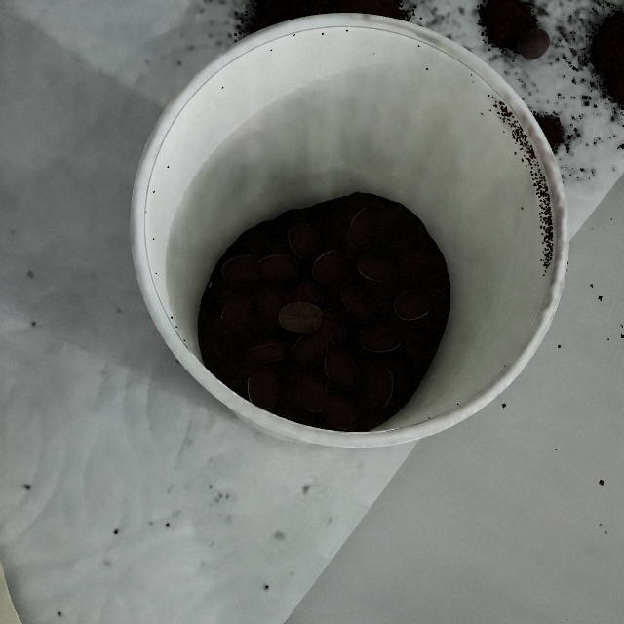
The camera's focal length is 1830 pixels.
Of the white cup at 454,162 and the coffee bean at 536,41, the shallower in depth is the white cup.
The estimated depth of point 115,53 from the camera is 49 centimeters.
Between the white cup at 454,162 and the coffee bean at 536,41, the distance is 9 centimeters.
